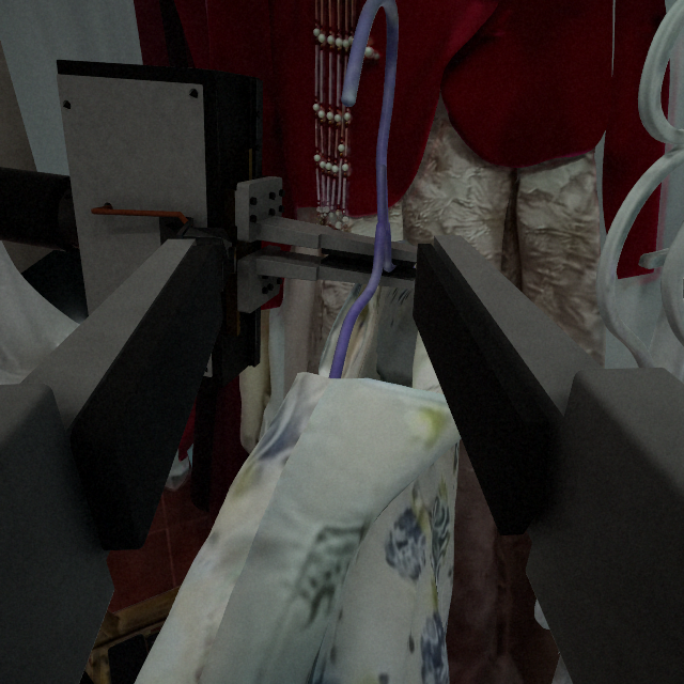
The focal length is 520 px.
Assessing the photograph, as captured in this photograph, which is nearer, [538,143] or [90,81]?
[90,81]

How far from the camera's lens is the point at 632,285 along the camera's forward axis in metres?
0.737

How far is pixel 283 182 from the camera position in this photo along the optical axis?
2.040ft

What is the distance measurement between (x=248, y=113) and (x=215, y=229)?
0.061m

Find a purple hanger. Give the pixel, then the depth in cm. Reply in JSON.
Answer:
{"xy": [337, 366], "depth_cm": 17.8}

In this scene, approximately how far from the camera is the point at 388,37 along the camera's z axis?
0.190m

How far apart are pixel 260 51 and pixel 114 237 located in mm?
391

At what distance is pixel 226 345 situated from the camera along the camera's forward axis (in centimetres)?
27.2

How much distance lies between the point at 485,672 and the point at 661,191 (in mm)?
804

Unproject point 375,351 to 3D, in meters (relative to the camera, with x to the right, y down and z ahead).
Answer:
(0.025, 0.007, 0.380)

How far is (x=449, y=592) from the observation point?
0.311 m

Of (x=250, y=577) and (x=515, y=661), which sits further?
(x=515, y=661)

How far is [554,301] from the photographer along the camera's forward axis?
25.19 inches

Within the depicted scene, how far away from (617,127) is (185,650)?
72.7 centimetres

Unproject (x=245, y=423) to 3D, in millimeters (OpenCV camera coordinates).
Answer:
(-187, 158, 998)

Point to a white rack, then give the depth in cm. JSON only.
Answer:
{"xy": [666, 336], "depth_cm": 41.0}

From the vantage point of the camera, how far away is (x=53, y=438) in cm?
3.5

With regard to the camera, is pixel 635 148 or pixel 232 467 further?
pixel 232 467

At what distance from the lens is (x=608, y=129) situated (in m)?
0.647
